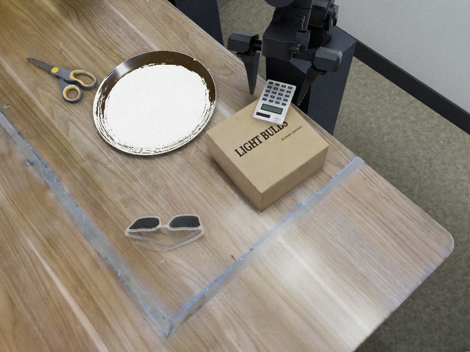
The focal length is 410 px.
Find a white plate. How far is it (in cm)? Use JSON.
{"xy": [156, 87], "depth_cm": 88.5}
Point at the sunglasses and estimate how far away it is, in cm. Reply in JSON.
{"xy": [148, 223], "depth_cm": 73.8}
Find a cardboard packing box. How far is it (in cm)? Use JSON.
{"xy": [277, 154], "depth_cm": 69.5}
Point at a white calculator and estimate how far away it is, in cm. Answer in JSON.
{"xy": [273, 102], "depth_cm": 73.2}
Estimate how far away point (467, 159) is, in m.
1.661
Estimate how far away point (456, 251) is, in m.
1.516
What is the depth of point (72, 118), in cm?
87.9
